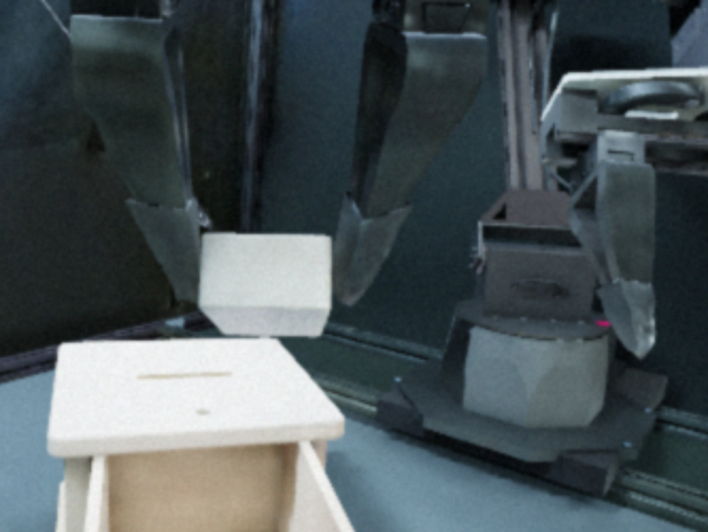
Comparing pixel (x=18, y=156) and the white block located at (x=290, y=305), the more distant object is pixel (x=18, y=156).
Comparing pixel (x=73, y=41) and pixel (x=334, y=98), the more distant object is pixel (x=334, y=98).
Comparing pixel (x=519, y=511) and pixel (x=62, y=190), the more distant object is pixel (x=62, y=190).
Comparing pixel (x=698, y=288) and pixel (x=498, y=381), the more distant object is pixel (x=698, y=288).
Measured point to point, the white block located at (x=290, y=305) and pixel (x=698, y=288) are 24.9 inches apart.
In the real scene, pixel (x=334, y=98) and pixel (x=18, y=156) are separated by 14.9 inches, point to point.
